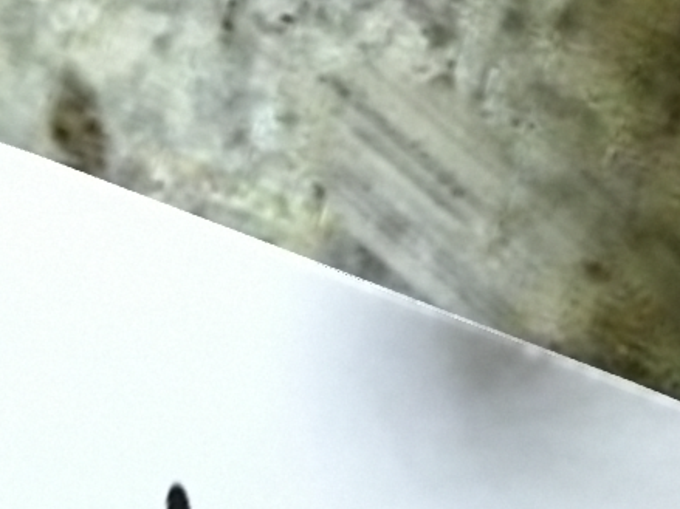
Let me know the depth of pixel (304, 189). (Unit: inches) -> It's 6.9 in away.
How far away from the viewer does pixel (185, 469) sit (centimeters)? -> 12.9 cm or so.
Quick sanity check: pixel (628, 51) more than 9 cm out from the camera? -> yes
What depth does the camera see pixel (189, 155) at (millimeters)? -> The depth is 175 mm.
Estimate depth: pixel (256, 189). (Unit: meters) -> About 0.176 m from the camera.
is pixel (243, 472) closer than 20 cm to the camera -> yes
